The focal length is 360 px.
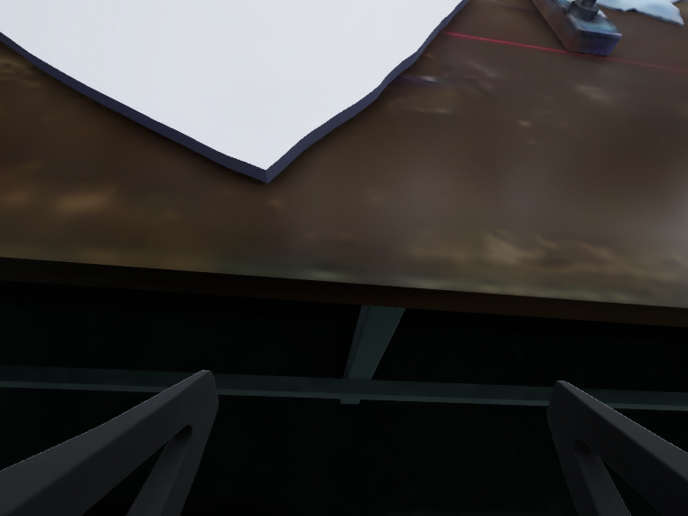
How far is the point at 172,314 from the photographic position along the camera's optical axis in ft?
3.51

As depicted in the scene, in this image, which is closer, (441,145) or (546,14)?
(441,145)

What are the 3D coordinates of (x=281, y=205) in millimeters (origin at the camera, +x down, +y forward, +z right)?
(-31, 213, -36)

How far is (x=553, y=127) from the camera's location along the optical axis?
28.1cm

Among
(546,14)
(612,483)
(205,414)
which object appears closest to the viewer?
(612,483)

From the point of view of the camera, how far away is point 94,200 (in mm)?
205

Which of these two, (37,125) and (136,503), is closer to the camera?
(136,503)

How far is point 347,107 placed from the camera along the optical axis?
0.829ft

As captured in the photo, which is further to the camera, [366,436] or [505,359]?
[505,359]

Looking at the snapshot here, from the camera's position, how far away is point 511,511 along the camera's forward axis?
84.7 centimetres

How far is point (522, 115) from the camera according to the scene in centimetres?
28.7

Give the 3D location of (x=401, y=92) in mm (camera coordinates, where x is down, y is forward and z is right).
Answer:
(-138, 290, 49)

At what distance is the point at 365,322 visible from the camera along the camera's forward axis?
512 mm

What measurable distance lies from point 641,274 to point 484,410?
0.90m

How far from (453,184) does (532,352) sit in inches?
40.96

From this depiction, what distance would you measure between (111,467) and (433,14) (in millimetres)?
426

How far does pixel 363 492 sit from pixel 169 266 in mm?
878

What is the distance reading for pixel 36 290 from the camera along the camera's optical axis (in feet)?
3.55

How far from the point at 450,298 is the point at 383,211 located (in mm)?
65

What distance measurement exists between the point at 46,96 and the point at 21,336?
104.8 cm

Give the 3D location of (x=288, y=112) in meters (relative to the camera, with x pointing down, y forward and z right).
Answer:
(-0.100, 0.244, -0.037)

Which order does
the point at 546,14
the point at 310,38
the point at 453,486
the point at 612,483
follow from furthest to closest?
the point at 453,486 > the point at 546,14 > the point at 310,38 > the point at 612,483

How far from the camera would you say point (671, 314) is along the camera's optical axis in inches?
7.85
